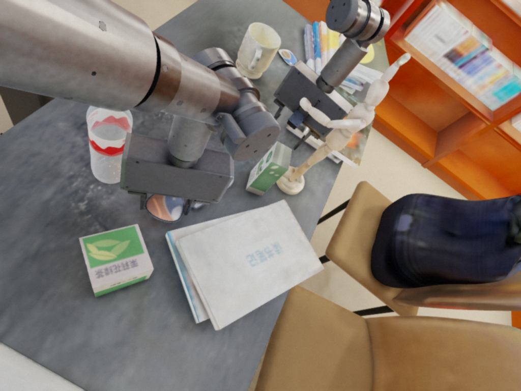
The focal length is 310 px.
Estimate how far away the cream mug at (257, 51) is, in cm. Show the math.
Physical span ≈ 8.6 cm
Edge pixels: (241, 43), (272, 59)
Span in the image = √((272 - 241)² + (59 - 43)²) = 35 px
Distance = focal length · physical span / span in the image = 310 · 8.6 / 35 = 76.2 cm
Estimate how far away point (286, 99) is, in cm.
69.2
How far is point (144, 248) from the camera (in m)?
0.485
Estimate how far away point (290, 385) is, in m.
0.820
